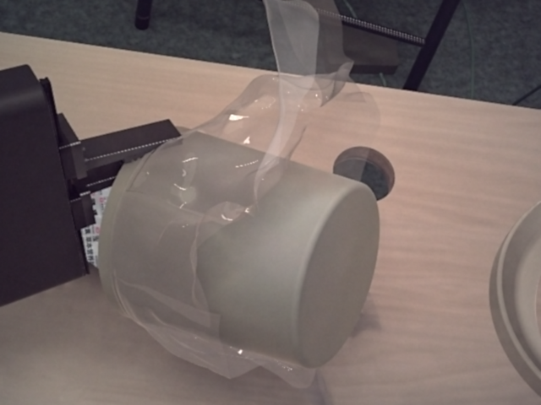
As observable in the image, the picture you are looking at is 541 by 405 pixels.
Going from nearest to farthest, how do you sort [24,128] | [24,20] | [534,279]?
[534,279]
[24,128]
[24,20]

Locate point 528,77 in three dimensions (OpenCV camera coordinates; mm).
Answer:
(421, -205, 1699)

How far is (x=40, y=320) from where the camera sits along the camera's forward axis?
2.398ft

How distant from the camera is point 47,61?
82.7 centimetres

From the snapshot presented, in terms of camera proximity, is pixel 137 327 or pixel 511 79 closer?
pixel 137 327

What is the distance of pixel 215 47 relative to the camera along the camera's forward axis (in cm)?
163.1

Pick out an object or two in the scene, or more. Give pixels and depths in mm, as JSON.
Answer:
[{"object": "clear plastic bag", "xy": [310, 123], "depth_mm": 711}]

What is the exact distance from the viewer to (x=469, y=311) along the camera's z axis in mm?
784

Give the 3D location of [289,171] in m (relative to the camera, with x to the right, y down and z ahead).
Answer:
(0.011, -0.019, 0.624)

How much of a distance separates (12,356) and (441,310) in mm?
314

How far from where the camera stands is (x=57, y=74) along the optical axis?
2.700 ft

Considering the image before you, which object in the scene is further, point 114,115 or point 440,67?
point 440,67

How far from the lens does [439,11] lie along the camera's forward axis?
1489 mm

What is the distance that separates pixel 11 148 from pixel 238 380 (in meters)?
0.248

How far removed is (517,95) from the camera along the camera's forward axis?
1.678m

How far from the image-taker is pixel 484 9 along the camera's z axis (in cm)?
174.9

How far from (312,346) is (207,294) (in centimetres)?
7.0

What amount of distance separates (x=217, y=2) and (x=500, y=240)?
96.1 centimetres
